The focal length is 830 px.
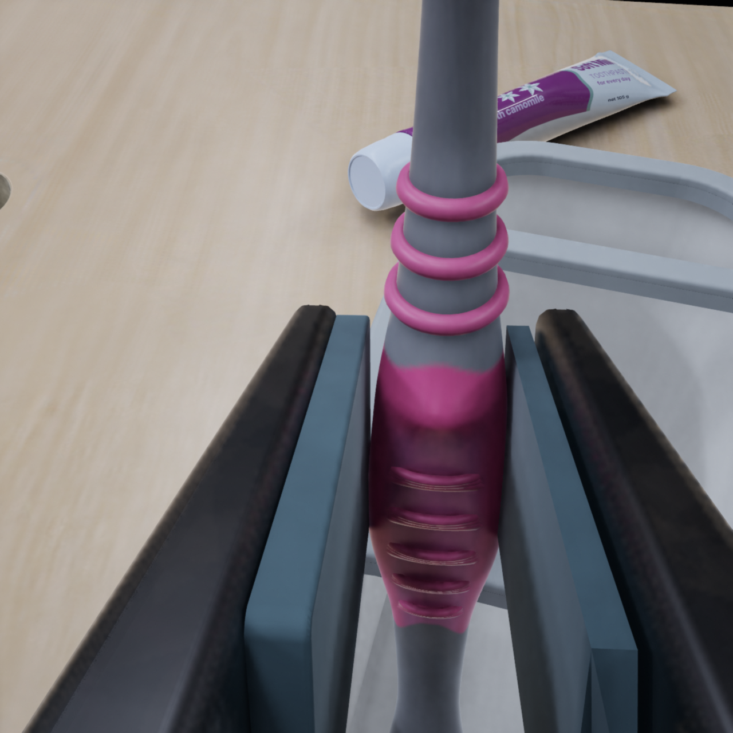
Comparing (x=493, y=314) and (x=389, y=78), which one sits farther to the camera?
(x=389, y=78)

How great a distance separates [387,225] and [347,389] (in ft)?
0.992

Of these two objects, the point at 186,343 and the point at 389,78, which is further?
the point at 389,78

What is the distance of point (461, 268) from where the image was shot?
63mm

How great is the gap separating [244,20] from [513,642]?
1.609 feet

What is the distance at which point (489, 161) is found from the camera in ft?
0.204

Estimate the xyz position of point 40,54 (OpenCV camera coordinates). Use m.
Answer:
(-0.179, -0.171, 0.455)

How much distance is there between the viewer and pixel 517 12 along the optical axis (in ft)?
1.673

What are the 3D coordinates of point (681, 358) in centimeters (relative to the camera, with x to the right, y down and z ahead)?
(8.2, -0.2, 21.7)

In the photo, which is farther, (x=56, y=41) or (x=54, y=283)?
(x=56, y=41)

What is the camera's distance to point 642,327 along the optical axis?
0.220m

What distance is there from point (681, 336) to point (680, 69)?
0.310 meters

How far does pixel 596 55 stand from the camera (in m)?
0.442

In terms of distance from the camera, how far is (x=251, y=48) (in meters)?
0.467

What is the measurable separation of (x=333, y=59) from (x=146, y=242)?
182mm

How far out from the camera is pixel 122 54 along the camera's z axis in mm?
457

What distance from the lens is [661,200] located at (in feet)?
0.638

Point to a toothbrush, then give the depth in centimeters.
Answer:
(434, 315), 6.5 centimeters
